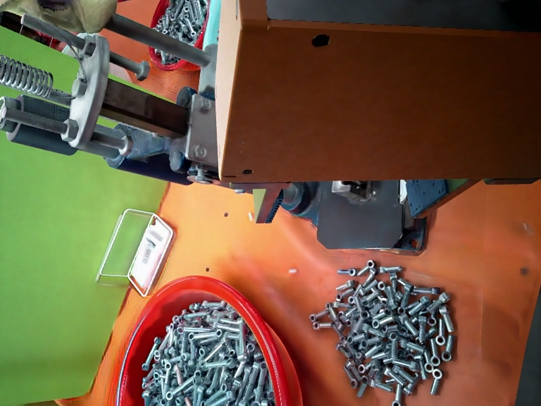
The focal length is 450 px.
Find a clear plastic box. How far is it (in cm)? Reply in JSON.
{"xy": [128, 230], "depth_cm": 84.5}
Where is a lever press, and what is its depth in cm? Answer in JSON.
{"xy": [188, 156], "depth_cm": 34.6}
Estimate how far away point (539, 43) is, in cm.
11.2
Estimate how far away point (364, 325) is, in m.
0.518
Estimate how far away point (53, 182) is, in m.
0.733
